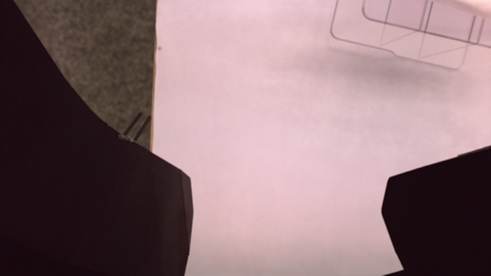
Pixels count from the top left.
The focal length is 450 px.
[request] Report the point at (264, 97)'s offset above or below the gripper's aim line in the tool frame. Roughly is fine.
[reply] The up/down offset of the point at (264, 97) from the tool axis, in the tool frame, is 4in down.
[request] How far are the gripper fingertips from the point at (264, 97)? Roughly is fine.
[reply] From the fingertips, the distance to the point at (264, 97) comes to 12in.
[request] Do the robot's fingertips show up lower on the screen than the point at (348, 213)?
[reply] No.
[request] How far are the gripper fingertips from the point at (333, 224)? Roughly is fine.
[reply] From the fingertips, the distance to the point at (333, 224) comes to 13in.
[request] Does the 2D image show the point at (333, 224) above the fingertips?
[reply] No.
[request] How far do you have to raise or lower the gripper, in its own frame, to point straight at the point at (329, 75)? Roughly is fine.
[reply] In the gripper frame, the vertical correction needed to align with the point at (329, 75) is 4in down.
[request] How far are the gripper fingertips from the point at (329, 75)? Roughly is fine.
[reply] From the fingertips, the distance to the point at (329, 75) comes to 12in.
